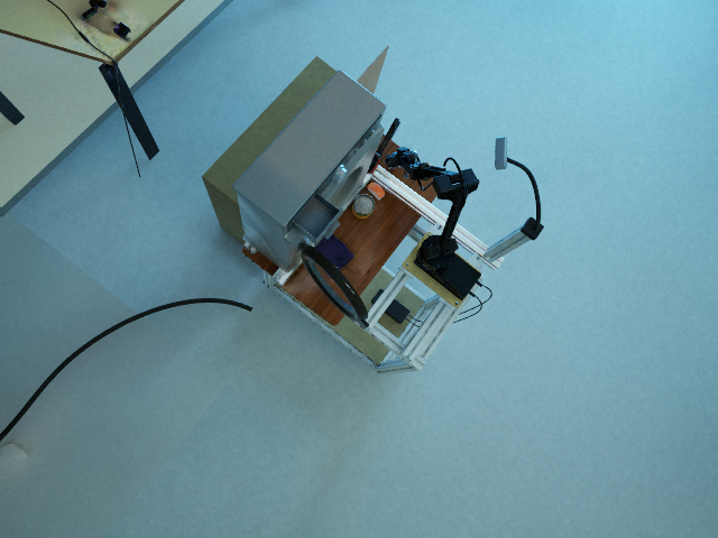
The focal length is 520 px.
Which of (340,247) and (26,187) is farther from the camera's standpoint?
(26,187)

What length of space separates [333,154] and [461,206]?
34.1 cm

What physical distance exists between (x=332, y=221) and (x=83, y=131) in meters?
1.721

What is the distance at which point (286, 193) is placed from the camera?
1132 mm

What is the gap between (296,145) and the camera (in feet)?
3.805

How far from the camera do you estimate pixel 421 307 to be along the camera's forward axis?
226.3cm

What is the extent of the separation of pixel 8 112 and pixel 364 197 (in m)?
1.651

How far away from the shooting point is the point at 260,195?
1.123 metres

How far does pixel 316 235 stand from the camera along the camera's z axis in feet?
3.922

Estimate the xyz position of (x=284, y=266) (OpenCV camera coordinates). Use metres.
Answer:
(-0.210, -0.008, 1.480)

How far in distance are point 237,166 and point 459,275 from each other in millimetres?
841

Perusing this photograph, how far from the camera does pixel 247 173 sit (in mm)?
1129

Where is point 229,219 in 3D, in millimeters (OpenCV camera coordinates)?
(-506, -195, 2055)

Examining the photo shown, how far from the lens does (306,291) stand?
1.583 metres

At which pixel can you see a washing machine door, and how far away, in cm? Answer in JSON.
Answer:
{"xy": [332, 284], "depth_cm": 139.8}

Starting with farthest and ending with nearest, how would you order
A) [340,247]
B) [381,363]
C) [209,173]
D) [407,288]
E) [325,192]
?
[407,288], [381,363], [209,173], [340,247], [325,192]

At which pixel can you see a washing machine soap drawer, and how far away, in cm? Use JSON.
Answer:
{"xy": [307, 221], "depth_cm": 120.0}

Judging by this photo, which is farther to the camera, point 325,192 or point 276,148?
point 325,192

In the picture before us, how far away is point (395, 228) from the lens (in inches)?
65.69
